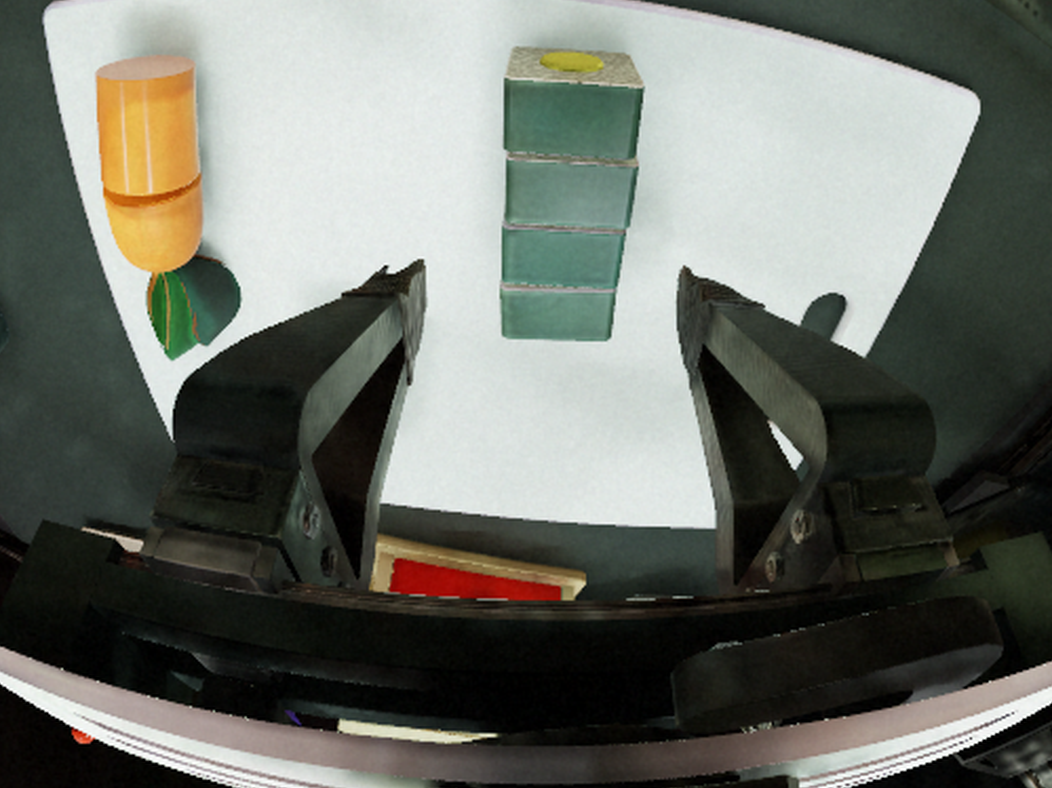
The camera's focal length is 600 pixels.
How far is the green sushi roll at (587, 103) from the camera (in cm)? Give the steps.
Real span: about 3.6 cm
Edges: (503, 98), (642, 107)
Span in the image = sqrt((642 - 503)^2 + (107 - 98)^2) = 139 px
Depth = focal length * real span / span in the image = 600 * 3.6 / 139 = 15.5 cm
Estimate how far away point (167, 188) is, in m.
0.17
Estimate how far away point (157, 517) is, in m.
0.07
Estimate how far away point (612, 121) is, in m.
0.15
